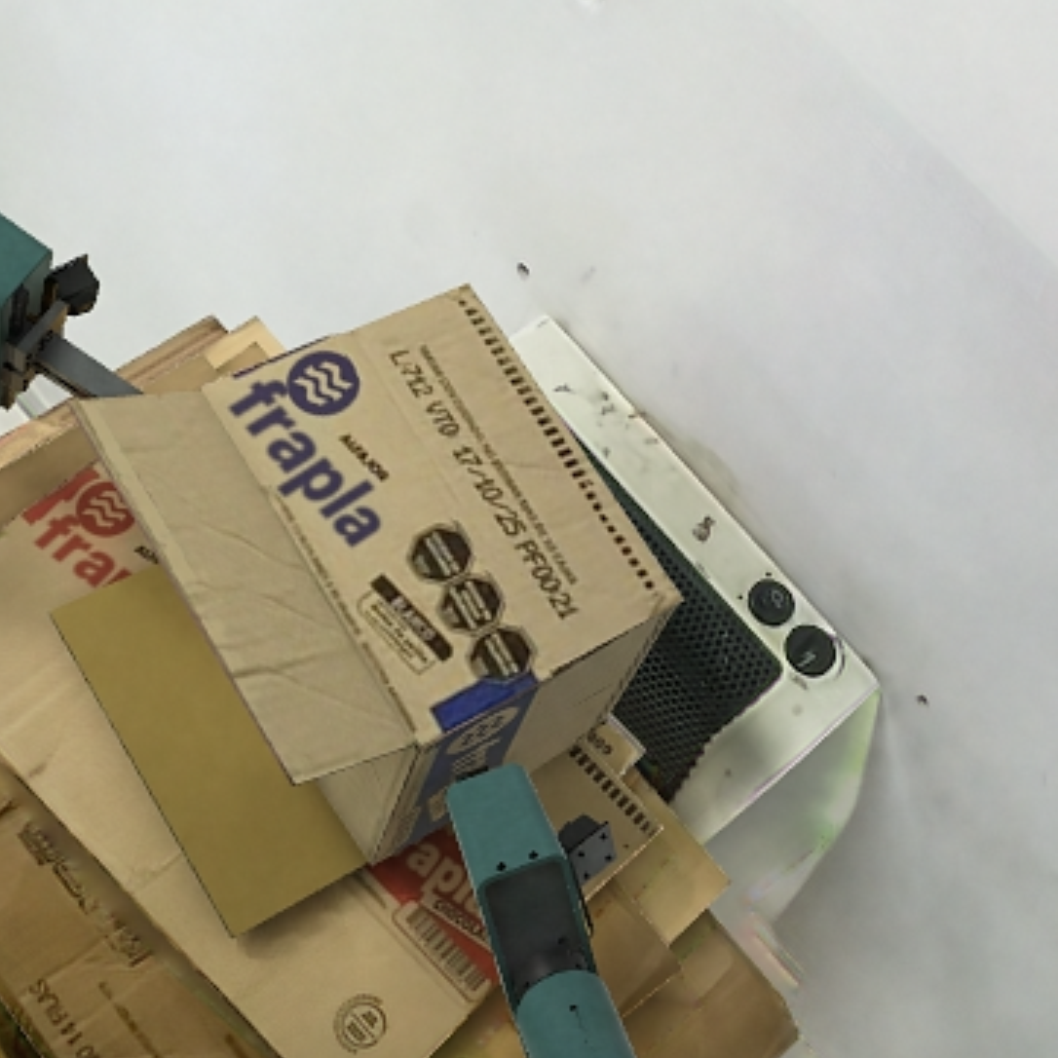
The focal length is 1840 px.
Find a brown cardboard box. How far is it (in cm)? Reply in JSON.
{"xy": [320, 498], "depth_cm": 98.0}
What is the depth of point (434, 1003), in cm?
107.5
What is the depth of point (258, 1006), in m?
1.050
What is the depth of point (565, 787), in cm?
116.2
